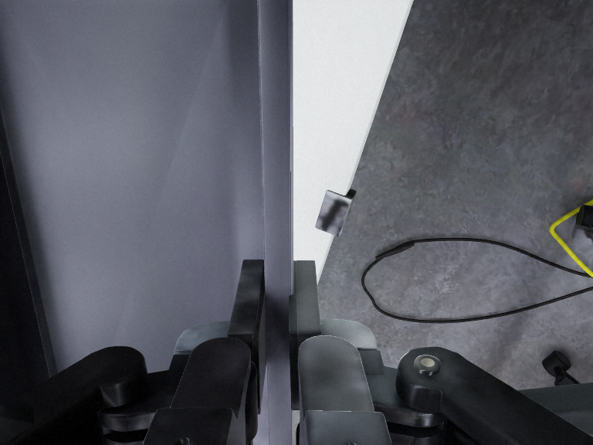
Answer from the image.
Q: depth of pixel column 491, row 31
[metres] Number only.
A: 1.095
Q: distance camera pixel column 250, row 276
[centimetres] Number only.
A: 13.1
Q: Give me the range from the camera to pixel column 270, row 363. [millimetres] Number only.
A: 133
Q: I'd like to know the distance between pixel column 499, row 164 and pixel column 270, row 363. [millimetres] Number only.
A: 1173
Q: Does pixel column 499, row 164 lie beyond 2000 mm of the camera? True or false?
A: False.
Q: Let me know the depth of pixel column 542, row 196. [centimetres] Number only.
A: 118.7
